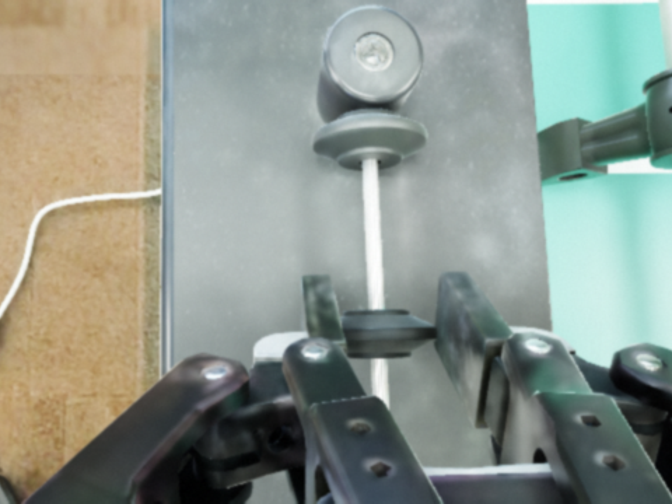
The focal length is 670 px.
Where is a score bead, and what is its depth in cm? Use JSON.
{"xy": [363, 331], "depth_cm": 16.3}
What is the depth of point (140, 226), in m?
1.060
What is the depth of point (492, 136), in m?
0.206
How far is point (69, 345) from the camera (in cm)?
102.9
